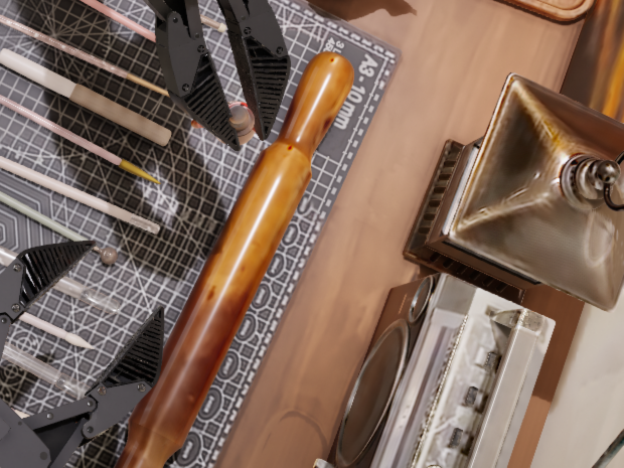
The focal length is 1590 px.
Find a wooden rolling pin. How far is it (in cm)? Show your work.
Position in the image: (225, 263)
Opposite edges: (210, 252), (262, 278)
Size in the image = √((262 - 210)² + (278 - 252)²) = 58 px
Real size ≈ 4.1 cm
Depth = focal length × real size / size in the image = 1590 × 4.1 / 58 = 112.4 cm
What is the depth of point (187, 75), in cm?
93.7
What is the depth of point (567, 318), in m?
1.200
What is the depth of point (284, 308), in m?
1.159
